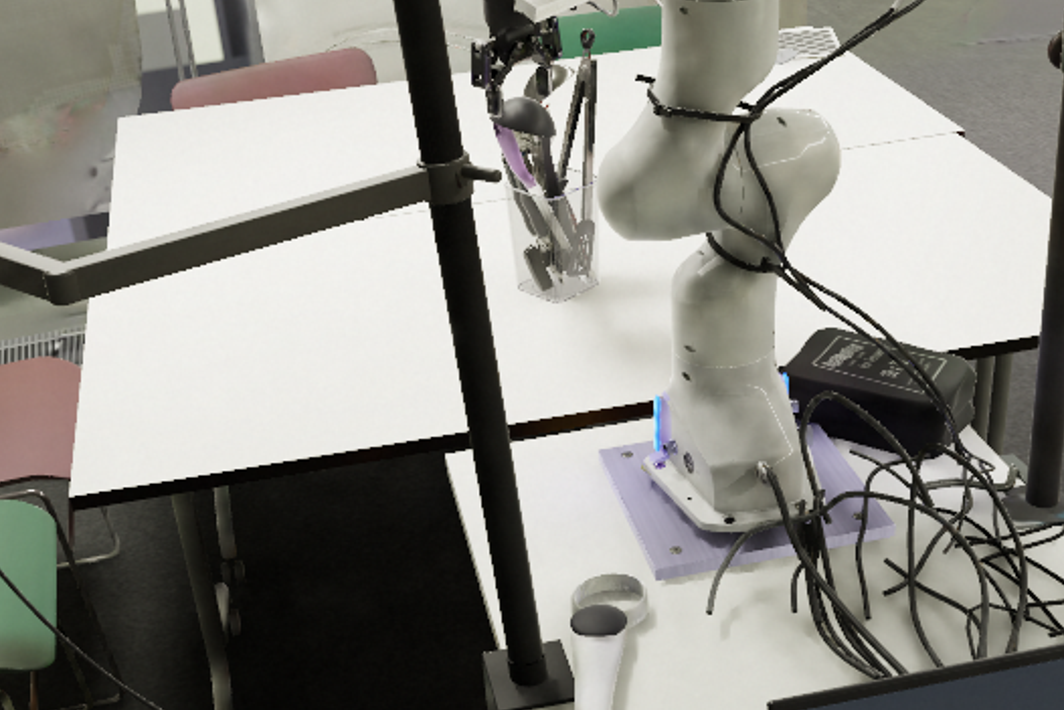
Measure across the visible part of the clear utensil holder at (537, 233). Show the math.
Real size ≈ 12.6 cm
Edges: (511, 242), (598, 231)
Apparent size = √((598 − 511)² + (242 − 231)²) = 88 px
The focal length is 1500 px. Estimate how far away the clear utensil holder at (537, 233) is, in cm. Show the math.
Depth = focal length × real size / apparent size = 1500 × 12.6 / 88 = 214.8 cm
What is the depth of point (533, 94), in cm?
206.9
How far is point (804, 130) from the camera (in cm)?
148.4
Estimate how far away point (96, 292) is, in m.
1.046
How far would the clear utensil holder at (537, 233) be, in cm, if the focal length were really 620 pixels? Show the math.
Depth = focal length × real size / apparent size = 620 × 12.6 / 88 = 88.8 cm
